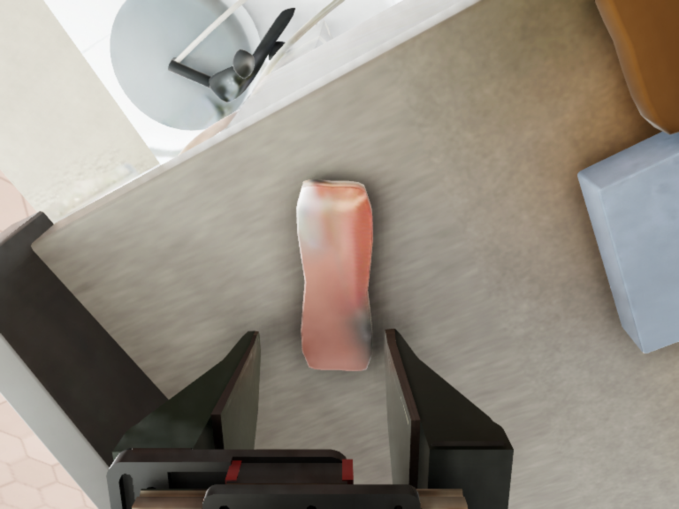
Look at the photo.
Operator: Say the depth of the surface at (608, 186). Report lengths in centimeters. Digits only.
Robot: 16.5
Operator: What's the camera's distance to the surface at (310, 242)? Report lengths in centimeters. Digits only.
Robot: 18.4
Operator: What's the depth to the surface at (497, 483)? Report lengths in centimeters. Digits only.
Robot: 13.5
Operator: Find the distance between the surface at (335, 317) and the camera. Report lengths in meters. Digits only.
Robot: 0.200
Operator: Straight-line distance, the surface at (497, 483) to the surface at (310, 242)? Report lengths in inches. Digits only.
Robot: 3.8
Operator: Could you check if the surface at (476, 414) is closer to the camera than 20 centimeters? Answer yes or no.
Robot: yes
